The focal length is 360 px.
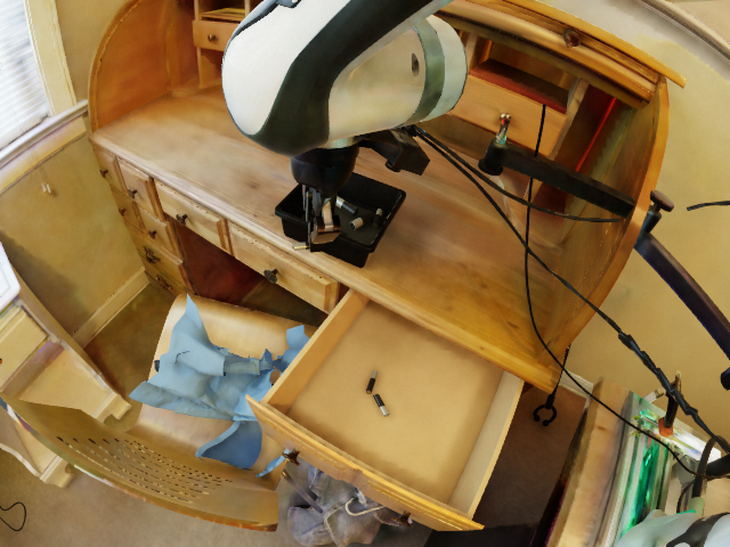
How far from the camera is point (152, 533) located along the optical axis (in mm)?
781

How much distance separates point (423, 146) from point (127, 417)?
130.9 centimetres

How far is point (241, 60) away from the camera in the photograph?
16.5cm

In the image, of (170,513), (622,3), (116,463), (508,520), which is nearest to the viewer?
(116,463)

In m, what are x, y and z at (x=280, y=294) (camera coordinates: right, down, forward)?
(-0.351, 0.087, 1.446)

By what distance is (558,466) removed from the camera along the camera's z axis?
108.9 centimetres

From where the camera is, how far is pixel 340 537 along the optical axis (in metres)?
0.839

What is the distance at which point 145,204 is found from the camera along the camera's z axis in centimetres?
80.3

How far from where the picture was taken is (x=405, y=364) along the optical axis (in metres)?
0.643

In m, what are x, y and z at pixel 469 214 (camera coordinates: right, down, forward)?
(0.207, -0.116, 0.682)

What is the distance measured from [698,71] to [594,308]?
0.726m

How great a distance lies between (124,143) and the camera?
726mm

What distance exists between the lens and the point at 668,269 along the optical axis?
0.339m

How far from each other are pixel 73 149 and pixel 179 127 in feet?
1.352

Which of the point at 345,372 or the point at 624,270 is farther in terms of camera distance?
the point at 624,270

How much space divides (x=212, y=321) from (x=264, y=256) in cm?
30.8

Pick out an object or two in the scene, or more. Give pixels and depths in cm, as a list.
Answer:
- blue cloth [204, 388]: 63.0 cm

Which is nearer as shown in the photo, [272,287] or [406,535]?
[406,535]
